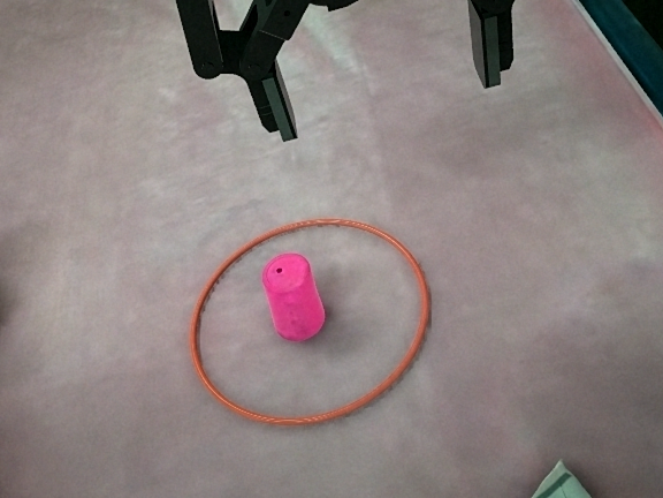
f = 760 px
Report the depth value at the small bright pink cylinder at (282, 283). Round it. Answer in a sentence.
It's about 41 cm away.

How far does the surface at (310, 319) lie from the point of view of this shot? Round it. Answer in a sentence.
It's roughly 43 cm from the lens.

For this image, determine the depth of the surface at (652, 91). Round it. Answer in a sentence.
The camera is 51 cm from the surface at (652, 91).

Guess how far the orange ring at (382, 389) is from the lens. Round it. Tell me briefly.
41 cm or so.

How long would a straight line from the orange ring at (382, 389) to the small bright pink cylinder at (282, 283) be? Round it. Tell me briefly.
Around 8 cm, point to point.

I wonder if the surface at (655, 72) is further away from the camera than the surface at (289, 22).
yes

